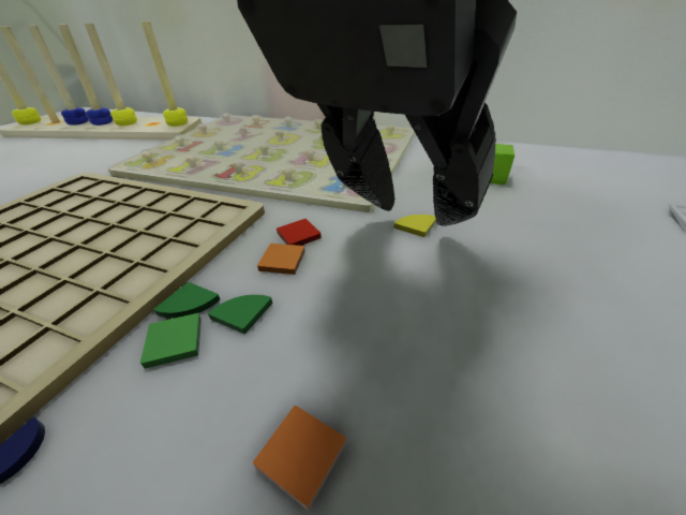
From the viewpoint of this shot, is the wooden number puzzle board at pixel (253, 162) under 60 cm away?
Yep.
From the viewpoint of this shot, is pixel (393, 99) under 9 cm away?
Nope.
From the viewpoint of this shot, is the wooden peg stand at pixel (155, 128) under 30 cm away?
Nope.
